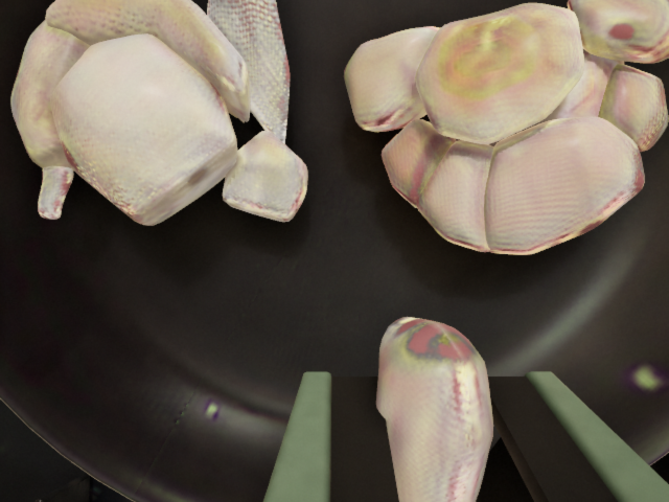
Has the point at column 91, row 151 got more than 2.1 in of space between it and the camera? yes
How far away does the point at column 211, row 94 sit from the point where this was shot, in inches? 3.8 in
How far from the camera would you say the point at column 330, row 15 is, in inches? 4.8 in
